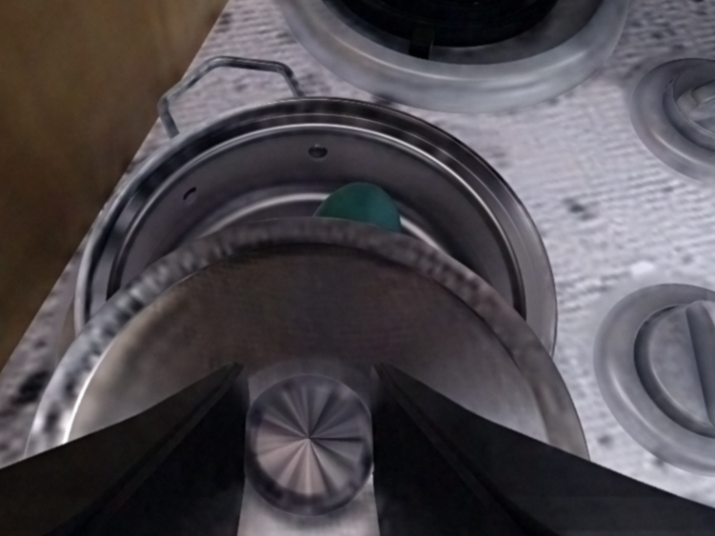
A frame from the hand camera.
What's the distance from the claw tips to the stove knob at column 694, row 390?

Around 121 millimeters.

